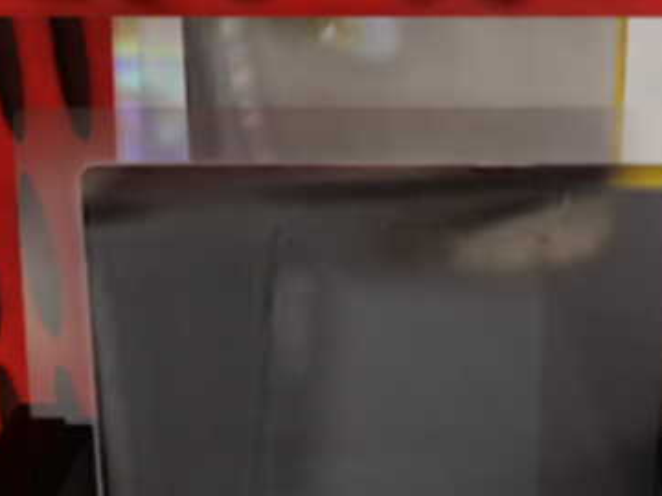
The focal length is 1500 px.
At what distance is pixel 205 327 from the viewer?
166mm

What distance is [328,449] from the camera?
17.0 cm

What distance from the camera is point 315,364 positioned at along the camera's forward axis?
16.7 centimetres

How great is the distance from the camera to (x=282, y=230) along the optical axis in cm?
16.2

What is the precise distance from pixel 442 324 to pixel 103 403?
39mm

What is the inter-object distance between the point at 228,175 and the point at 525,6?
3.8 cm

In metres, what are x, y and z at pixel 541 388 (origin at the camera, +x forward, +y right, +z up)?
(0.166, 0.023, -0.016)

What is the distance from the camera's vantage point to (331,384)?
16.7 centimetres

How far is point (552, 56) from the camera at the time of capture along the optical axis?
0.205m

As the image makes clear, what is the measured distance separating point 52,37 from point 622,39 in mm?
96

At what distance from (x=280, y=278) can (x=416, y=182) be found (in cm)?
1.8

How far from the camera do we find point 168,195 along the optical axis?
16.1 centimetres

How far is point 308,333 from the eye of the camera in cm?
16.6

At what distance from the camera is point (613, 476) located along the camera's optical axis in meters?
0.169

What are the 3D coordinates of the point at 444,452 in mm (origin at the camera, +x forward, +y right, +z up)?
(169, 13, -23)

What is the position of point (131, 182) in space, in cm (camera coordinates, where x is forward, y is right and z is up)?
(16.1, -2.1, 0.7)

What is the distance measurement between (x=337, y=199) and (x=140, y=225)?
21 mm
